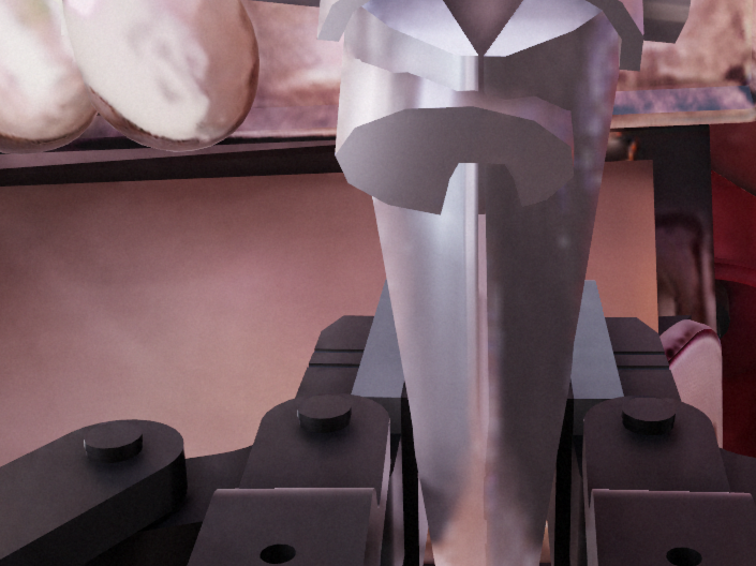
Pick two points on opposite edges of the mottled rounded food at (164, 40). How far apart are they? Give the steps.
Real span ≈ 7.3 cm
Edges: (79, 69), (247, 13)
Apparent span = √((247 − 79)² + (69 − 13)²) = 177 px
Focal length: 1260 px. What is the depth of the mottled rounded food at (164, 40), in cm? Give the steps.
Depth = focal length × real span / apparent span = 1260 × 7.3 / 177 = 52.0 cm
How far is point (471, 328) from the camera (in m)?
0.068
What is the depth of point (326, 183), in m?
0.559
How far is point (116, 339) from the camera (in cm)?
50.7
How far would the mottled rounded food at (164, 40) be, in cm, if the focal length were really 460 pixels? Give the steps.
Depth = focal length × real span / apparent span = 460 × 7.3 / 177 = 19.0 cm
